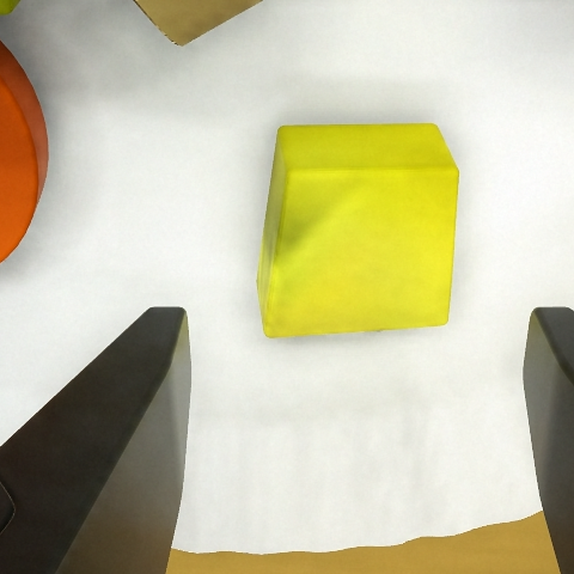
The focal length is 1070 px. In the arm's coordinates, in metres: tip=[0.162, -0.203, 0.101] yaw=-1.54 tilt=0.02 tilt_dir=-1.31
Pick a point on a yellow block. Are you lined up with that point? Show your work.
Yellow block: at (373, 237)
Going straight down, the gripper lands at: (349, 257)
Error right in the picture: about 0.003 m
Error up in the picture: about 0.003 m
Picture right, in the arm's axes = (cos(yaw), sin(yaw)) = (cos(-1.54), sin(-1.54)) = (0.031, -1.000)
Picture up, in the arm's axes = (-sin(yaw), cos(yaw)) = (1.000, 0.031)
Move = error right * picture right + error up * picture up = 0.003 * (0.031, -1.000) + 0.003 * (1.000, 0.031) = (0.003, -0.003) m
Goal = tip + move = (0.162, -0.203) + (0.003, -0.003) = (0.165, -0.206) m
Distance to move = sqrt(0.003^2 + (-0.003)^2) = 0.004 m
Lined up (within 0.02 m)? 0.004 < 0.02, so yes
